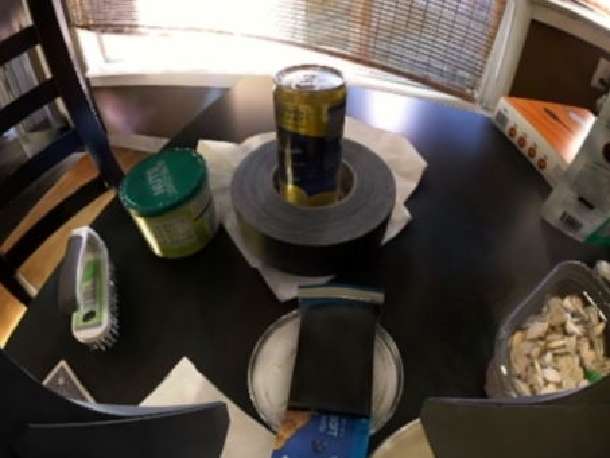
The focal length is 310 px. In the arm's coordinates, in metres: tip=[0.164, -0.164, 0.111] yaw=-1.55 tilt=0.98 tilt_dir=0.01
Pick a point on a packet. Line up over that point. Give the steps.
Packet: at (313, 455)
Going straight down, the gripper lands at: (322, 423)
Gap right in the image ≈ -0.004 m
Gap up in the image ≈ -0.017 m
Image right, in the arm's axes = (cos(yaw), sin(yaw)) = (cos(-1.55), sin(-1.55)) = (0.021, -1.000)
Image up, in the arm's axes = (-sin(yaw), cos(yaw)) = (1.000, 0.021)
Move = gap right * image right + gap up * image up = -0.004 * (0.021, -1.000) + (-0.017) * (1.000, 0.021) = (-0.017, 0.004) m
Target = tip + move = (0.164, -0.164) + (-0.017, 0.004) = (0.147, -0.160) m
Length of the move = sqrt((-0.017)^2 + 0.004^2) = 0.017 m
Lined up before moving (within 0.02 m)? 0.017 < 0.02, so yes
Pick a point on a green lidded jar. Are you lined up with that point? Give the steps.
Green lidded jar: at (183, 231)
Going straight down, the gripper lands at: (322, 423)
Gap right in the image ≈ -0.117 m
Gap up in the image ≈ 0.153 m
Image right, in the arm's axes = (cos(yaw), sin(yaw)) = (cos(-1.55), sin(-1.55)) = (0.021, -1.000)
Image up, in the arm's axes = (-sin(yaw), cos(yaw)) = (1.000, 0.021)
Move = gap right * image right + gap up * image up = -0.117 * (0.021, -1.000) + 0.153 * (1.000, 0.021) = (0.151, 0.120) m
Target = tip + move = (0.164, -0.164) + (0.151, 0.120) = (0.315, -0.044) m
Length of the move = sqrt(0.151^2 + 0.120^2) = 0.193 m
Lined up (within 0.02 m)? 0.193 >= 0.02, so no
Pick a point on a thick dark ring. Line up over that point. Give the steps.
Thick dark ring: at (337, 235)
Going straight down, the gripper lands at: (322, 423)
Gap right in the image ≈ 0.016 m
Gap up in the image ≈ 0.139 m
Image right, in the arm's axes = (cos(yaw), sin(yaw)) = (cos(-1.55), sin(-1.55)) = (0.021, -1.000)
Image up, in the arm's axes = (-sin(yaw), cos(yaw)) = (1.000, 0.021)
Move = gap right * image right + gap up * image up = 0.016 * (0.021, -1.000) + 0.139 * (1.000, 0.021) = (0.139, -0.013) m
Target = tip + move = (0.164, -0.164) + (0.139, -0.013) = (0.303, -0.177) m
Length of the move = sqrt(0.139^2 + (-0.013)^2) = 0.140 m
Lined up before moving (within 0.02 m)? 0.140 >= 0.02, so no
